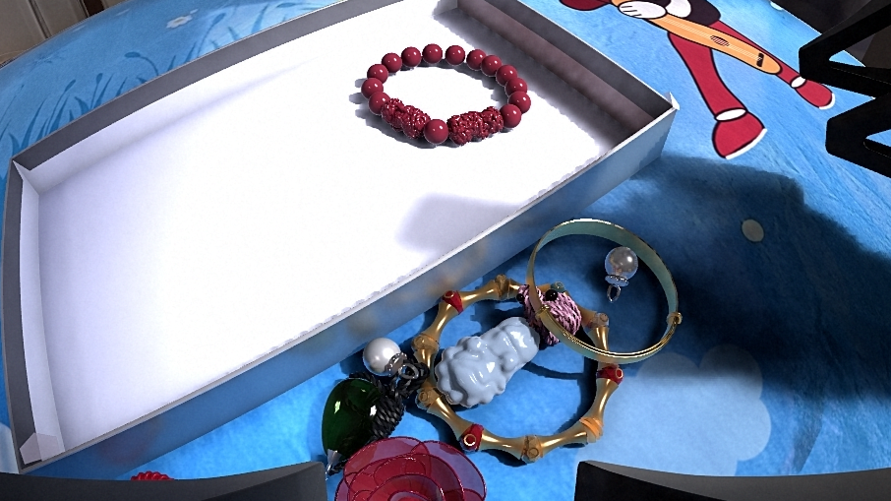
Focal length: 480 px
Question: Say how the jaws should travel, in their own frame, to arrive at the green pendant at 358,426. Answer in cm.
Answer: Move the gripper 2.9 cm left, 1.3 cm down and 6.1 cm forward.

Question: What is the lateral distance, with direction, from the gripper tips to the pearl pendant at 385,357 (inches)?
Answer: Approximately 0.8 in left.

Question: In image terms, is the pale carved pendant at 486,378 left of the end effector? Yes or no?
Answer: No

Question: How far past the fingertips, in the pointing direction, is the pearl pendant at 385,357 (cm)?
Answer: Estimated 7.2 cm.

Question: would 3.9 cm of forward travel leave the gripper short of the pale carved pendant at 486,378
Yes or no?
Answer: Yes

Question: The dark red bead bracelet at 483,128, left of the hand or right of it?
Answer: Easy: right.

